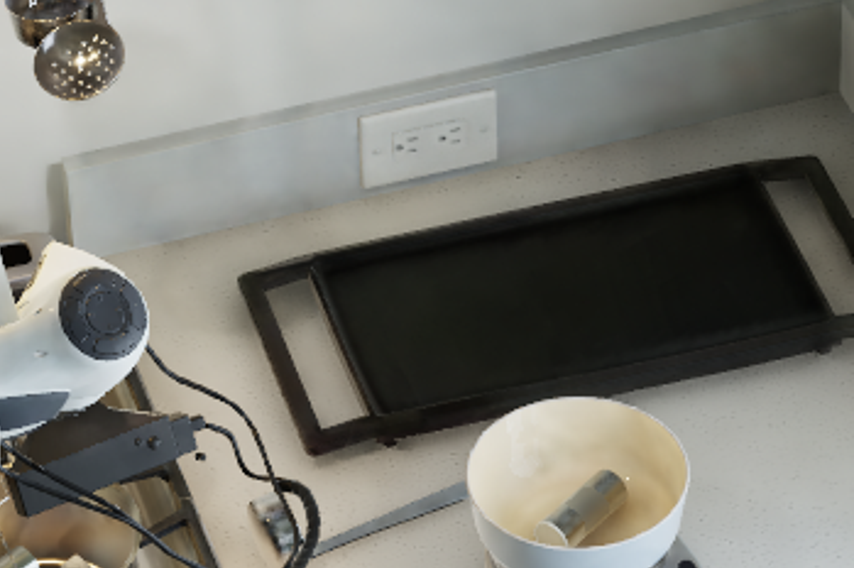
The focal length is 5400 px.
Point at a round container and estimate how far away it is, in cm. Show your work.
Pixel: (551, 466)
Opposite edges: (467, 493), (686, 493)
Size in the image = 686 - 467 = 219 px
True size ≈ 17.4 cm
Depth = focal length · true size / size in the image = 5400 · 17.4 / 219 = 429.0 cm
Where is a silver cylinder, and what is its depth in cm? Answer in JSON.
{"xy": [590, 500], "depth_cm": 429.9}
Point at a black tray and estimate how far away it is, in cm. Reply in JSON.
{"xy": [419, 363], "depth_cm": 452.5}
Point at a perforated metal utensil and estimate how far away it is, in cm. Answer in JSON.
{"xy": [79, 86], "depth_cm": 426.7}
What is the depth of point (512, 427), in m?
4.345
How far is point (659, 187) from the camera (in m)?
4.670
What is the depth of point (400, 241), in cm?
463.8
